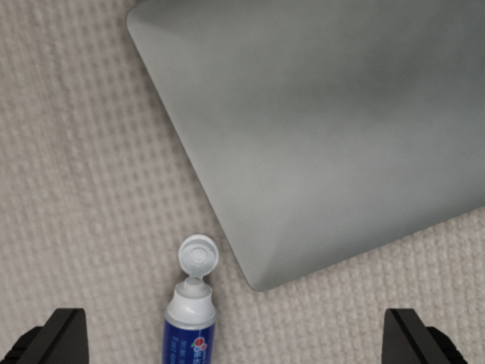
Along the gripper's pointing direction, how far is the fingertip plane from the toothpaste tube at (188, 302)? Reply in plain English. -> 176 mm from the fingertips.
How far is the fingertip position from point (24, 114)? Reply in plain English. -> It measures 263 mm.
How far does the camera sit from point (256, 43)? Reply in plain English. -> 319 mm or so.
Relative to the gripper, is the toothpaste tube at (188, 302) on the left? -> Yes.
